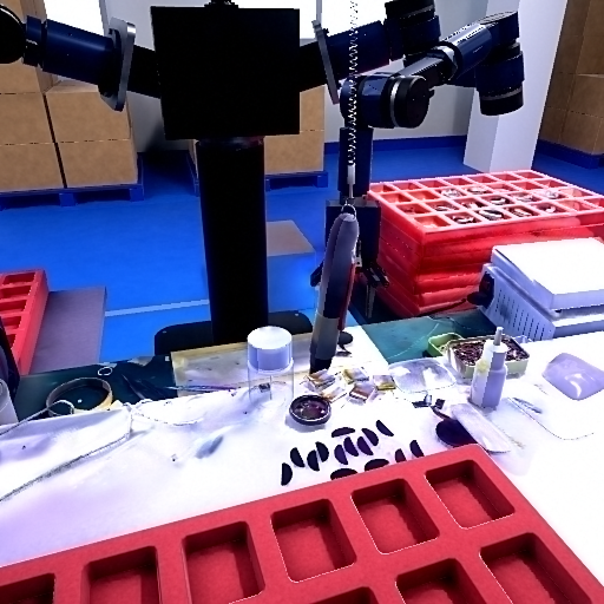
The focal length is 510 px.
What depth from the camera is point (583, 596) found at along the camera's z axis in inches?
14.83

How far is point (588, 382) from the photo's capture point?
2.063 ft

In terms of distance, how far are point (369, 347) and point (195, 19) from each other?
0.705 m

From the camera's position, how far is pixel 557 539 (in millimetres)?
414

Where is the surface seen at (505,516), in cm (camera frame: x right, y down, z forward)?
(18.0, 18.9, 45.2)

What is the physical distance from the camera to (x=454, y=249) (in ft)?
3.453

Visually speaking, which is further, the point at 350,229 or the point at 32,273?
the point at 32,273

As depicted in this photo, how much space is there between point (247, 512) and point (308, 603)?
0.093 metres

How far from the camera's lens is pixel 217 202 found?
118.0 centimetres

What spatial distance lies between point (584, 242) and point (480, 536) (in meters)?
0.679

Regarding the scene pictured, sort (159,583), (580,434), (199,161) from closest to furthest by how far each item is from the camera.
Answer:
(159,583)
(580,434)
(199,161)

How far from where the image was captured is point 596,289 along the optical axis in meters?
0.751

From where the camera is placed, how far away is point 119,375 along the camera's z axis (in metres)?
0.785

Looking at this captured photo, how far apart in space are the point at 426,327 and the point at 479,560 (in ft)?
1.791

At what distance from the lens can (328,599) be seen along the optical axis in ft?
1.219

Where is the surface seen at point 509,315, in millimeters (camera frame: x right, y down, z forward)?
(344, 23, 851)

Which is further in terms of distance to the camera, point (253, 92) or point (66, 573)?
point (253, 92)
